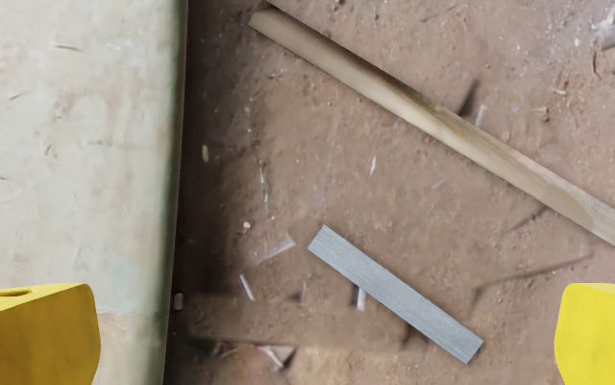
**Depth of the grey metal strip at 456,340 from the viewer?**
43 centimetres

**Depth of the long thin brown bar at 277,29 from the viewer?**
43 centimetres

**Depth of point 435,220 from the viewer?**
43 centimetres

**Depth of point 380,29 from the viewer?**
43 centimetres

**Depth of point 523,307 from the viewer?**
43 centimetres

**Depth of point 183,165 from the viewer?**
44 centimetres

